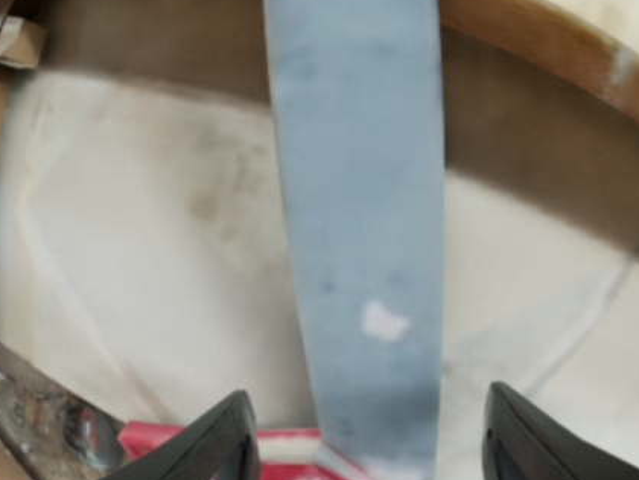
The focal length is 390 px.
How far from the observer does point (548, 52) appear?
84 mm

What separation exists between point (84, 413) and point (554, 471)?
1463 mm

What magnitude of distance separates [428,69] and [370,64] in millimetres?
12

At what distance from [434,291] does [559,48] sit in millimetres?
72

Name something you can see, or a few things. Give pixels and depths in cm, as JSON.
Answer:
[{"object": "red handled try square", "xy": [349, 279], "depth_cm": 9.6}]

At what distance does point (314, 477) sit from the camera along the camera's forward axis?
0.125m

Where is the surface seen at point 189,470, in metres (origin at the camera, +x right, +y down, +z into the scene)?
(-0.025, 0.040, 0.060)

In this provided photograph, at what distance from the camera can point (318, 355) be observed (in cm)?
10.6

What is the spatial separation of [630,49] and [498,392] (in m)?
0.088

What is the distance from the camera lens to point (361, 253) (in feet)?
0.307

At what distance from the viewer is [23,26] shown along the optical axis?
11.8cm

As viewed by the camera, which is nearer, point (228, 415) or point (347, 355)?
point (228, 415)

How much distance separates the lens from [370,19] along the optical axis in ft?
0.246

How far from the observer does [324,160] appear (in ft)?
0.288

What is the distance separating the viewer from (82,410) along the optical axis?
1.112 m

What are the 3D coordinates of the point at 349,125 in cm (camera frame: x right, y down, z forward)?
(0.6, -2.5, 8.4)
